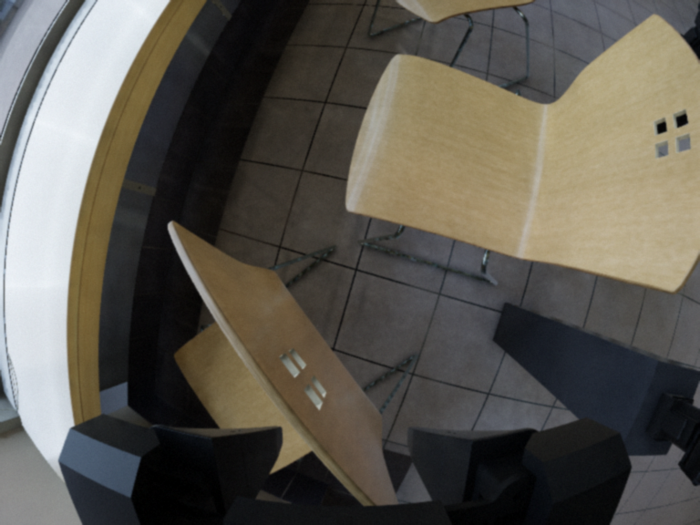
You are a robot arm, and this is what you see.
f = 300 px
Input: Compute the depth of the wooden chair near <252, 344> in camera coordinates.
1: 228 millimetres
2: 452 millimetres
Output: 1: 228 millimetres
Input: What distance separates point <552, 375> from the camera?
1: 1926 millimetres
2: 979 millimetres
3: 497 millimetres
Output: 3: 497 millimetres
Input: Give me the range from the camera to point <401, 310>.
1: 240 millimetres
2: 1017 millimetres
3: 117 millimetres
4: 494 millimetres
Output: 2: 1017 millimetres
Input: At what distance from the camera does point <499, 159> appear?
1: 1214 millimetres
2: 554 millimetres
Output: 2: 554 millimetres
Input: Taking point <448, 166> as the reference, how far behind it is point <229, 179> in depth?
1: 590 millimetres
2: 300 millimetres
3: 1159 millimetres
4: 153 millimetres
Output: 1: 590 millimetres
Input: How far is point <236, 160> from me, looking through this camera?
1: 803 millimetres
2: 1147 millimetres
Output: 2: 1147 millimetres
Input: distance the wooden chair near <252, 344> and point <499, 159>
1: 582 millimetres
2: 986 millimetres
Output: 1: 582 millimetres
